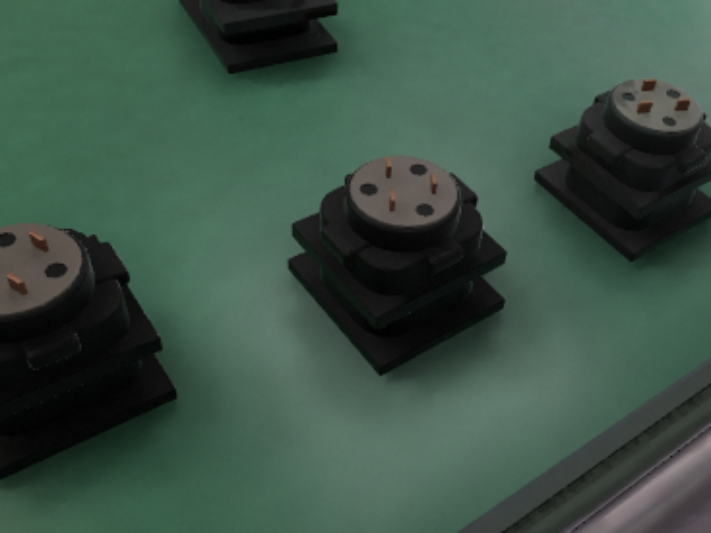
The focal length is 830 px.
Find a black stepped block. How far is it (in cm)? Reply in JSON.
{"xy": [628, 163], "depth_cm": 23.3}
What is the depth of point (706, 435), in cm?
17.1
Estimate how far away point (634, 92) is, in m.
0.24
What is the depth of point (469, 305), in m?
0.22
